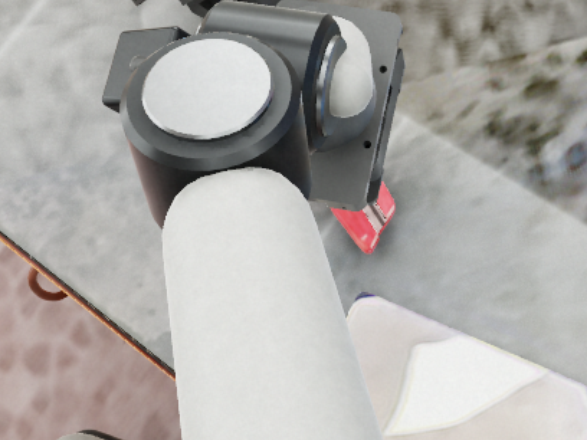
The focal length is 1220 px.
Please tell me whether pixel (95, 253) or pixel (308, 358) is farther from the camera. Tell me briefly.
In this photo, of pixel (95, 253) and pixel (308, 358), the more distant one is pixel (95, 253).
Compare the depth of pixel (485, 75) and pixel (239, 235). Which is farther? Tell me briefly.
Of pixel (485, 75) and pixel (239, 235), the camera is farther from pixel (485, 75).
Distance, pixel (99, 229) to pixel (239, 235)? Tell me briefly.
The distance of pixel (99, 229) from pixel (239, 235) is about 13.8 inches.
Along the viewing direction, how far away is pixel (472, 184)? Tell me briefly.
Measured from the camera, pixel (472, 184) is 27.6 inches away.
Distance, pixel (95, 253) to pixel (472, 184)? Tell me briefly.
The vector from pixel (95, 253) to pixel (472, 184) has a length of 8.9 inches.
